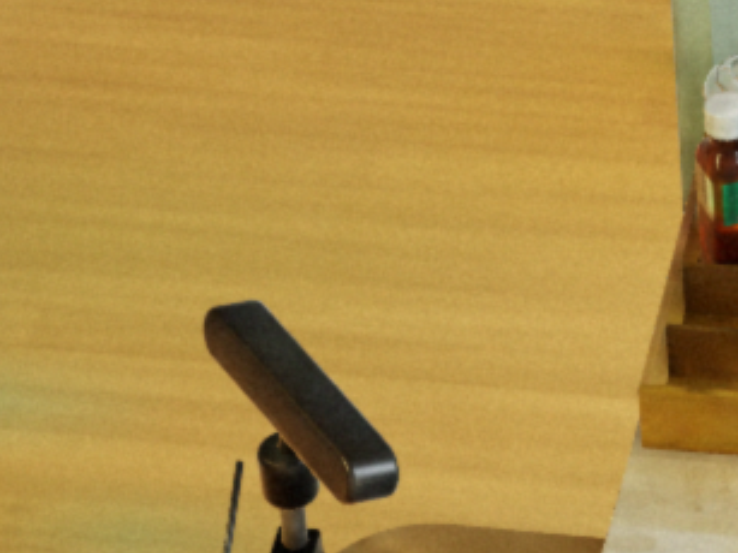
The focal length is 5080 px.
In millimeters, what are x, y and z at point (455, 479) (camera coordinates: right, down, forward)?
(77, 182, 4547)

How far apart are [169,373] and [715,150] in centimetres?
152.4

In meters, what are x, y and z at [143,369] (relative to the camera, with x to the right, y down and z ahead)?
(-0.209, 0.086, 4.701)

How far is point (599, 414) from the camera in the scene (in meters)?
4.598

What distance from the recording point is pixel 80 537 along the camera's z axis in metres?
4.530

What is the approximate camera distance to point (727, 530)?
3.136 meters

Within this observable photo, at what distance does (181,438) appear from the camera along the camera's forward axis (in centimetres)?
462.1

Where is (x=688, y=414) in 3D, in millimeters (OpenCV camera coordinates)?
(200, 86, 3173)

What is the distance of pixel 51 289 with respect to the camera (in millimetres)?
4802

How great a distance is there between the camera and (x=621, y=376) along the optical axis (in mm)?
4637

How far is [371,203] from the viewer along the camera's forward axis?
4862 millimetres

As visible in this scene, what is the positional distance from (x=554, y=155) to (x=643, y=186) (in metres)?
0.101

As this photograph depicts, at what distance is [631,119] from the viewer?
4929mm

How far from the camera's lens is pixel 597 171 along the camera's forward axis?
4.870 meters
